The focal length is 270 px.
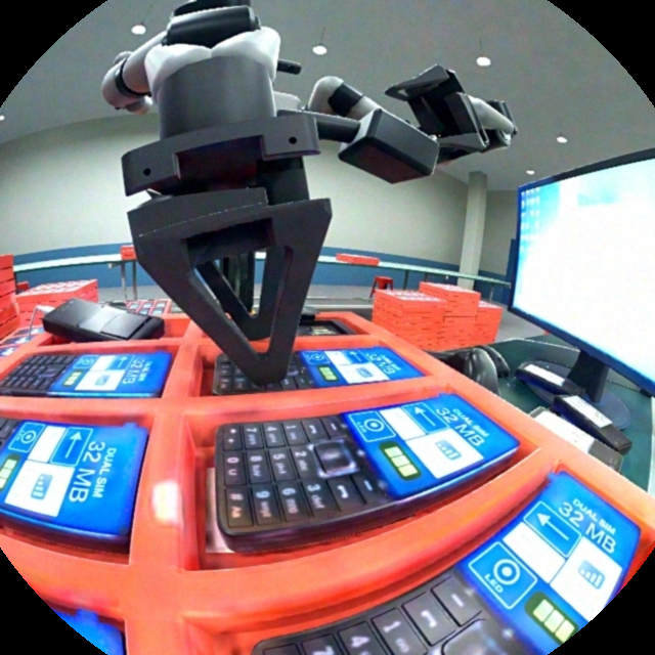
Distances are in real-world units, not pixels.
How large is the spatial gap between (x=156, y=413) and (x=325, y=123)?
147 millimetres

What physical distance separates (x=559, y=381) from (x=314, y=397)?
373mm

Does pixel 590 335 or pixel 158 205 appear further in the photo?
pixel 590 335

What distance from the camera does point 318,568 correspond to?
0.134 feet

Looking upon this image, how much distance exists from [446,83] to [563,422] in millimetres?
378

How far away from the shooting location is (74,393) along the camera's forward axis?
0.08m

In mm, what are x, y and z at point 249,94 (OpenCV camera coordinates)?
(-31, -93, 77)

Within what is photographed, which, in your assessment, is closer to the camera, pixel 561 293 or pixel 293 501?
pixel 293 501

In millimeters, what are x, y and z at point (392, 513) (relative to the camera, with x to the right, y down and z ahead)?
(19, 53, 63)

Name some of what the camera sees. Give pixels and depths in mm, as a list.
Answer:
- black phone (583, 411): 191 mm

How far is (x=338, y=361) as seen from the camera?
0.505 feet

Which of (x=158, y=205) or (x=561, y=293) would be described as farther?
(x=561, y=293)

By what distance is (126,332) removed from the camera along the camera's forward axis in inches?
6.10

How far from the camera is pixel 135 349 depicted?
13.5cm

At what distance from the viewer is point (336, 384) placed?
0.13 m

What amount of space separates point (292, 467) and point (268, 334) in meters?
0.10

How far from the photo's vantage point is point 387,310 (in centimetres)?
166.7

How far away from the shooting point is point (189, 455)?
78mm
